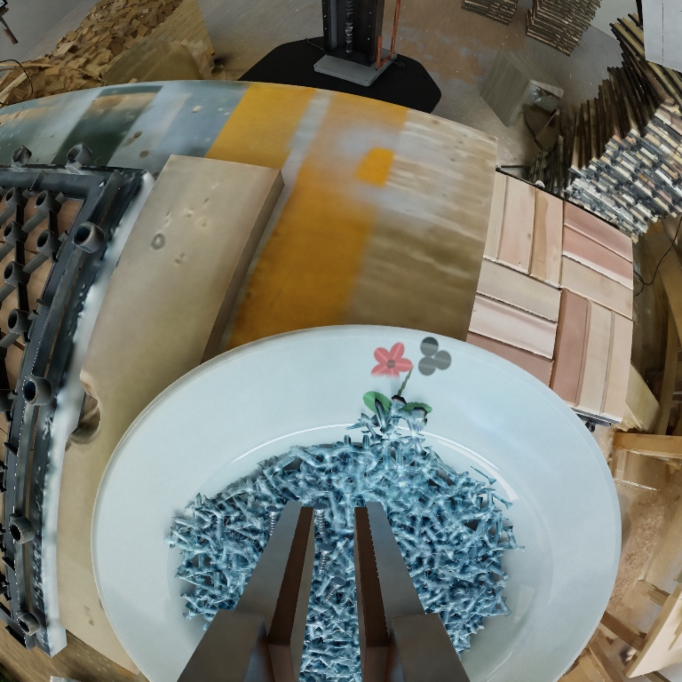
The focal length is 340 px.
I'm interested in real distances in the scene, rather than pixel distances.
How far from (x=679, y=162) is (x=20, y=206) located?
3.423 feet

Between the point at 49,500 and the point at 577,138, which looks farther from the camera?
the point at 577,138

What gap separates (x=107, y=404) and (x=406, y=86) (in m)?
0.953

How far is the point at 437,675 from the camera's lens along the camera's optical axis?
0.073 feet

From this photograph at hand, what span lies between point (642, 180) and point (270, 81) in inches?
39.07

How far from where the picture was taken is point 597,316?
36.3 cm

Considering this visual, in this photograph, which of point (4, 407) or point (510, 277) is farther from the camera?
point (510, 277)

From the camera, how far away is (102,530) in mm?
96

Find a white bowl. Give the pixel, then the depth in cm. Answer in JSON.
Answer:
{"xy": [307, 372], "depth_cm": 10.7}

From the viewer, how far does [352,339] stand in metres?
0.105

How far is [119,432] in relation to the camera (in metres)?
0.126

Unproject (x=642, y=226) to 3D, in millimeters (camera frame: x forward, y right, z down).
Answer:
(678, 864, -327)

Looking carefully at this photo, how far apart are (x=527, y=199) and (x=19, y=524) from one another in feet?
1.870

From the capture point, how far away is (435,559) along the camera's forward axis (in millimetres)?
115

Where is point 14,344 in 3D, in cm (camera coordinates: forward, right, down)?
(12.1, -16.9, 0.2)

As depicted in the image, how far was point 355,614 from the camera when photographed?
0.109 meters

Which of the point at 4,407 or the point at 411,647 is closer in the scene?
the point at 411,647

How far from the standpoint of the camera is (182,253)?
138 mm
